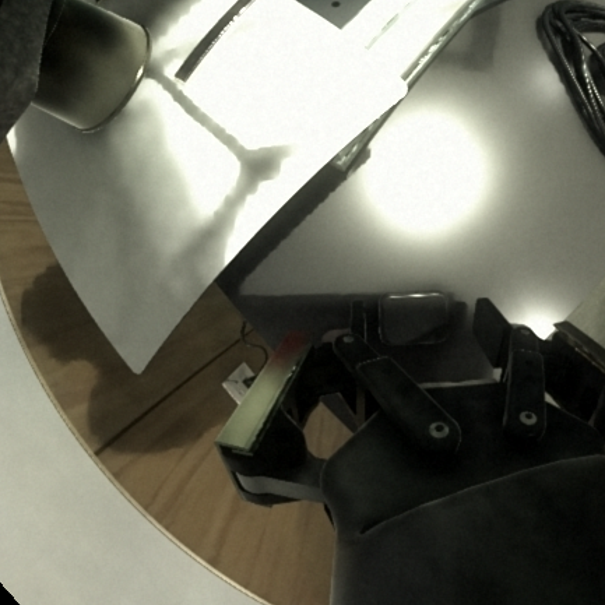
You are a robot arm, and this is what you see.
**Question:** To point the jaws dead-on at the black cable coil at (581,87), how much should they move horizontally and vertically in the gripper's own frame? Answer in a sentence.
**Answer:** Shift 12.6 cm right and 15.3 cm up.

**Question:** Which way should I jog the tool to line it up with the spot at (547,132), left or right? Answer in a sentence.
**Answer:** Pretty sure it's right.

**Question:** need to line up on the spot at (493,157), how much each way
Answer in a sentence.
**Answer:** It needs 5.0 cm right and 8.7 cm up.

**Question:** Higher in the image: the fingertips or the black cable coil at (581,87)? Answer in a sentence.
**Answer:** The black cable coil at (581,87) is higher in the image.

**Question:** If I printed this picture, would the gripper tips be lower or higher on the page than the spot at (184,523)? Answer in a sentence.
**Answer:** In the picture, the gripper tips appear higher than the spot at (184,523).

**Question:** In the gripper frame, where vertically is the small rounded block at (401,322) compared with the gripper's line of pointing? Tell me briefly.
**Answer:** Estimate: 1.1 cm down.

